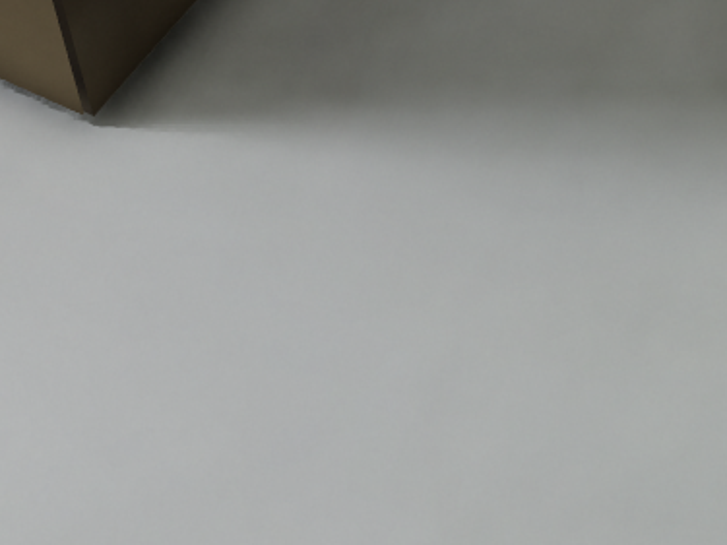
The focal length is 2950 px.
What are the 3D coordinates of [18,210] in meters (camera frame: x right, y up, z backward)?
(-0.034, 0.006, -0.299)

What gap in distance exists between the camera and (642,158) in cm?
29.2

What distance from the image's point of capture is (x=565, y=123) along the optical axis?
0.971ft

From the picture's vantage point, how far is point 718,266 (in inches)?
11.08

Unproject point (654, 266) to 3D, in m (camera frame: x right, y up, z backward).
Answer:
(0.028, 0.001, -0.283)

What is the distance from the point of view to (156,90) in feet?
1.008

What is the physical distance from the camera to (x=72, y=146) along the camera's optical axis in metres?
0.304

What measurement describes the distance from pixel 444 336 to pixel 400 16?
43mm

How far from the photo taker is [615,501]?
0.266 meters

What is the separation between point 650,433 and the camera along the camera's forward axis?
270mm

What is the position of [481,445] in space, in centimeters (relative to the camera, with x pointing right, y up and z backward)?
(1.1, -1.6, -27.2)

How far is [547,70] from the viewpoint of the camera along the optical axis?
11.85 inches

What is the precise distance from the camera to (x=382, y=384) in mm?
278

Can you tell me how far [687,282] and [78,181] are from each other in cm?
6.4
